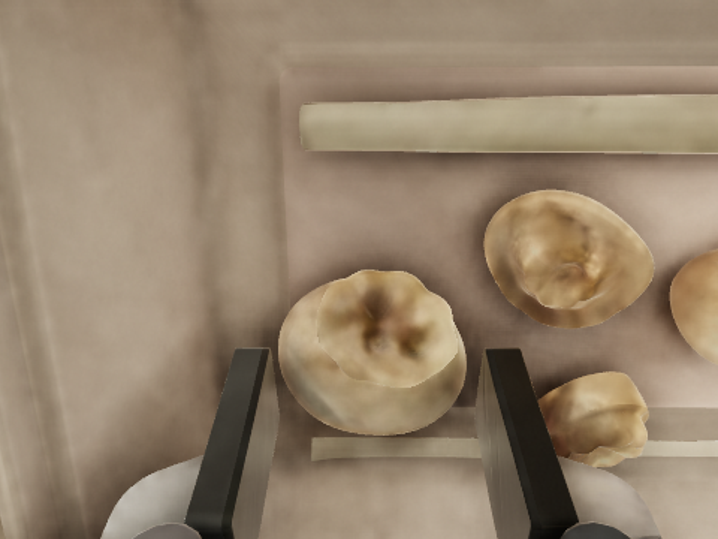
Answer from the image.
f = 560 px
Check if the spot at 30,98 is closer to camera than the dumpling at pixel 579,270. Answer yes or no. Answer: Yes.
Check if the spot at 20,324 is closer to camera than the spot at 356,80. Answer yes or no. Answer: Yes.
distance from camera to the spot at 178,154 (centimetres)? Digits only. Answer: 11.1
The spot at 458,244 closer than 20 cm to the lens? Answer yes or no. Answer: Yes.
